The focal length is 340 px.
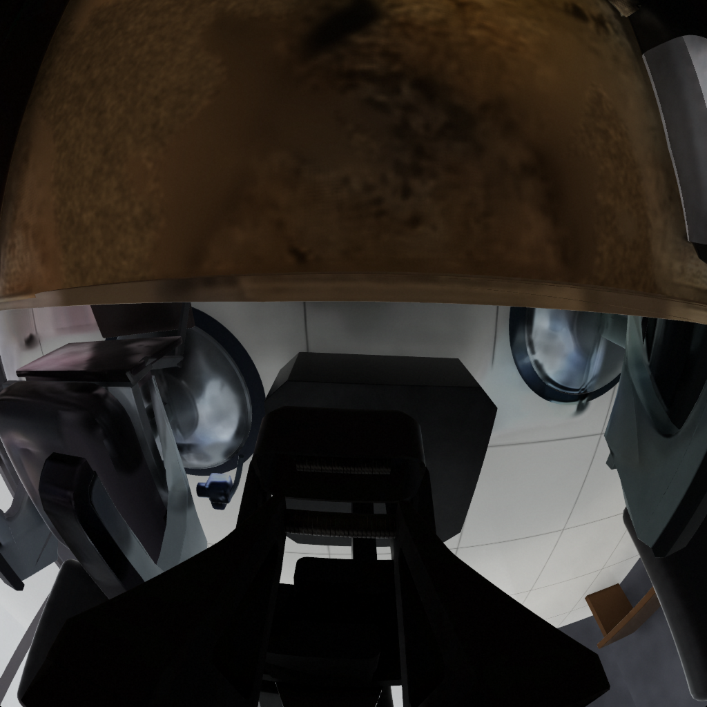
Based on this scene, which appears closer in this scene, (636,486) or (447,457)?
(636,486)

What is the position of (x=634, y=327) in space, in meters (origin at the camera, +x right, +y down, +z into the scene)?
(0.571, -0.053, 0.535)

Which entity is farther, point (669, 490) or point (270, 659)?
point (669, 490)

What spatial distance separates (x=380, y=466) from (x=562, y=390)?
3.945 ft

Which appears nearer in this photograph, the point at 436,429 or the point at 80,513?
the point at 80,513

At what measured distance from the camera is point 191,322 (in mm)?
889

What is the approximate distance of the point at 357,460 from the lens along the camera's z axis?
12.7 cm

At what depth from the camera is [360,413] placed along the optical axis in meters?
0.117

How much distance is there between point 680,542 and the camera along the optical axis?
1.025ft

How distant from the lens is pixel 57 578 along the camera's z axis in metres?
0.548

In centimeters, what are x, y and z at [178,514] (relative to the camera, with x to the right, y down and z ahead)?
(-35.6, 32.8, 58.4)

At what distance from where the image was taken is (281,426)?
0.110m

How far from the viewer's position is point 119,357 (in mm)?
599

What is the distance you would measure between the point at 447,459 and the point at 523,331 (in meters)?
0.480

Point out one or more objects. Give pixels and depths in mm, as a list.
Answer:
- dark ribbed rod (351, 527): 96 mm

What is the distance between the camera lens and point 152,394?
2.138ft

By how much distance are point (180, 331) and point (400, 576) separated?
2.857 feet

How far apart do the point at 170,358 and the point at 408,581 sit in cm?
76.4
